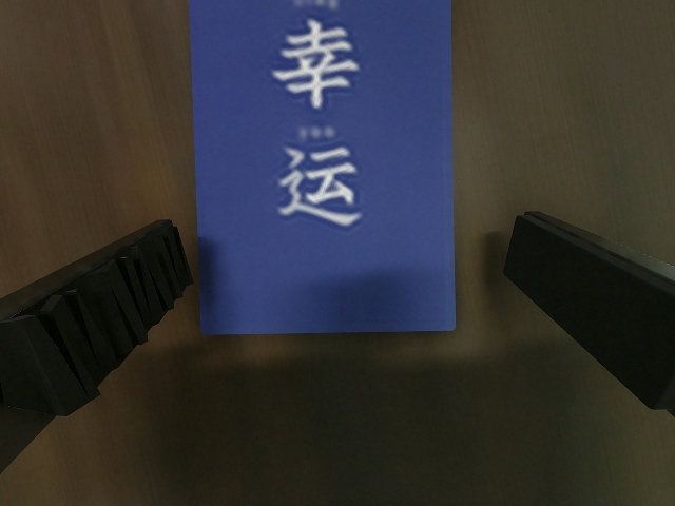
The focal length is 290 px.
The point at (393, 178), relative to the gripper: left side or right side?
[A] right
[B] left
A
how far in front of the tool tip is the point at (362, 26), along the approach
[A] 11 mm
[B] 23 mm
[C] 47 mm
C
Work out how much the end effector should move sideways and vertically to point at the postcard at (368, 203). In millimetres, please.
Right 8 mm; up 8 mm.
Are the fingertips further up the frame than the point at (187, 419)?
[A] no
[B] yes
B
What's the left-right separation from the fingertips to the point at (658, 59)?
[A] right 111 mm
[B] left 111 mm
A
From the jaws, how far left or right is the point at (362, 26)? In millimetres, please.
Right 6 mm.
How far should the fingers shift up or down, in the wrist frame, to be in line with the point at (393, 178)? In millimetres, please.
Up 16 mm.
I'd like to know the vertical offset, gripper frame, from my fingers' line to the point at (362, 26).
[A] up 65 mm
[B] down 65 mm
A
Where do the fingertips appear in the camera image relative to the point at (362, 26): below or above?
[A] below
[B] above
A
